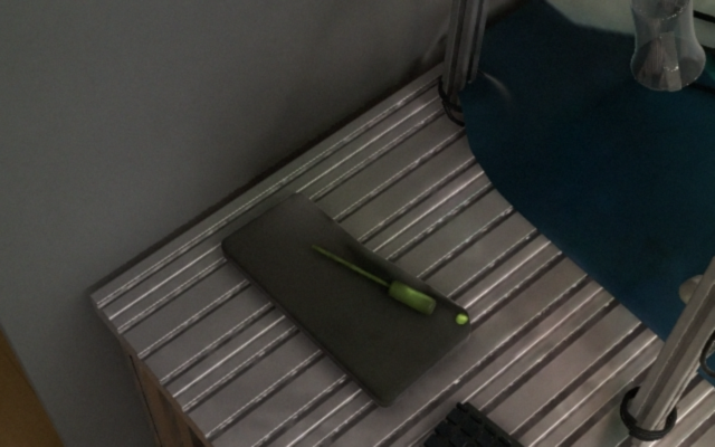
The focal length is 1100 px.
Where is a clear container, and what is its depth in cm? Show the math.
Location: (661, 51)
Edge pixels: (635, 46), (699, 44)
Apparent span = √((699 − 635)² + (46 − 44)²) = 64 px
Physical span ≈ 7.7 cm
Distance from the camera = focal length × physical span ÷ apparent span = 1100 × 7.7 ÷ 64 = 132.3 cm
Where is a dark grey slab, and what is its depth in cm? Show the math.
Location: (389, 354)
Edge pixels: (267, 210), (434, 369)
Apparent span = √((434 − 267)² + (369 − 210)²) = 231 px
Physical span ≈ 26.5 cm
Distance from the camera = focal length × physical span ÷ apparent span = 1100 × 26.5 ÷ 231 = 126.2 cm
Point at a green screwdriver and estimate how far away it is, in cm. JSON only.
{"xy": [409, 295], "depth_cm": 117.0}
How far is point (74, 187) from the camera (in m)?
1.100
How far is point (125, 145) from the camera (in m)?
1.113
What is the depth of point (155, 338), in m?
1.183
